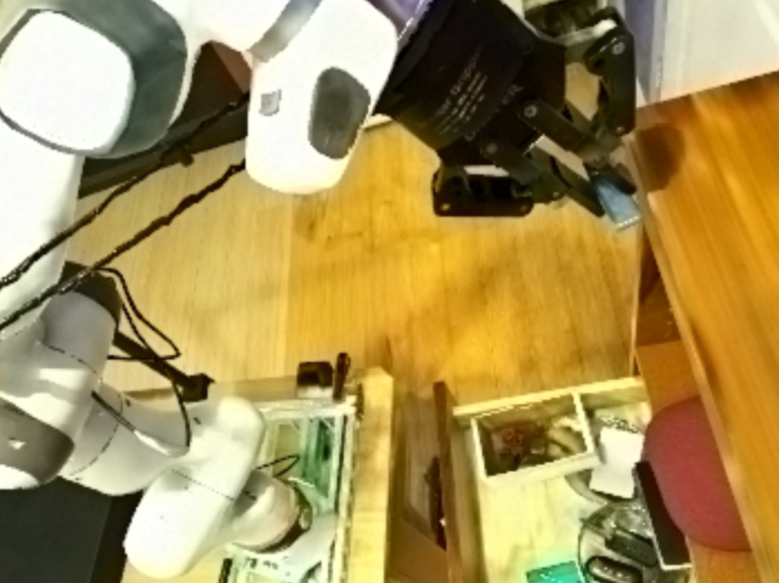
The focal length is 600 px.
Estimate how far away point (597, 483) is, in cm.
78.9
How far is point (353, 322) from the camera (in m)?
2.255
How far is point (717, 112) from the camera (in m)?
0.408
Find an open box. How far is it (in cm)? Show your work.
Position in the image: (576, 450)
Opposite edges: (478, 456), (591, 428)
Apparent size = √((591 − 478)² + (456 − 428)²) = 116 px
Actual size ≈ 14.6 cm
Distance from the camera = focal length × actual size ÷ apparent size = 600 × 14.6 ÷ 116 = 75.5 cm
